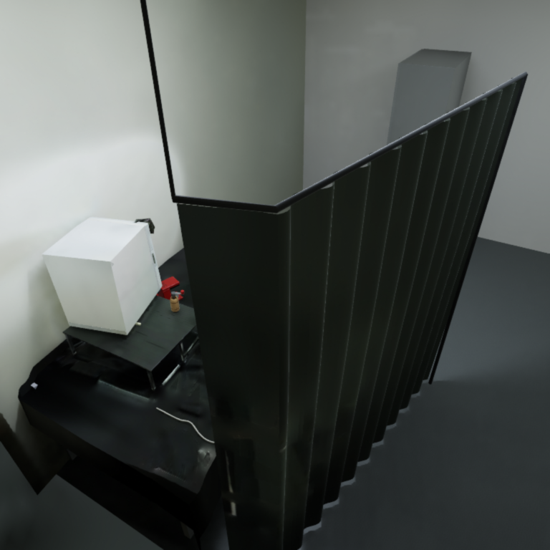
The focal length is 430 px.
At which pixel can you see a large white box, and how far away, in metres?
(85, 280), 2.115 metres

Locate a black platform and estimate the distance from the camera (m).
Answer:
(140,341), 2.272 m

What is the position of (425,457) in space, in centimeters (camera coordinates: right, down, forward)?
(93.5, 113.6, 269.5)

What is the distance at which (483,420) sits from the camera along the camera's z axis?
2.905 meters

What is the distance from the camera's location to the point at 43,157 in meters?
2.064

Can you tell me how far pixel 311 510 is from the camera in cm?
223.5

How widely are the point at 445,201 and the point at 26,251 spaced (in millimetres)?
1930

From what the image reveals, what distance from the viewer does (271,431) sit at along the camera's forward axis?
1412 millimetres

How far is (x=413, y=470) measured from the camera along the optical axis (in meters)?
2.625

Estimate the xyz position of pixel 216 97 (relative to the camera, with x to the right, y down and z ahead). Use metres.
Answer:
(-0.444, -1.350, 3.294)

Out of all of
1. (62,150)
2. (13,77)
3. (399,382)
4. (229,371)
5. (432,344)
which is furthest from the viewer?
(432,344)

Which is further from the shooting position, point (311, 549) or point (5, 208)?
point (311, 549)

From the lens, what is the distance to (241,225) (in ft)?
3.198

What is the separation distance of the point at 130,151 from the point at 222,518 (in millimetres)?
2183

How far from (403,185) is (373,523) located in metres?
1.929

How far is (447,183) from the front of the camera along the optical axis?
169.0 cm

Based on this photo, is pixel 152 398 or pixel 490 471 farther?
pixel 490 471

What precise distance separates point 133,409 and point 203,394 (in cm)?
34.7

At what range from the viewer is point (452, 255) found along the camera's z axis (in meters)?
2.190
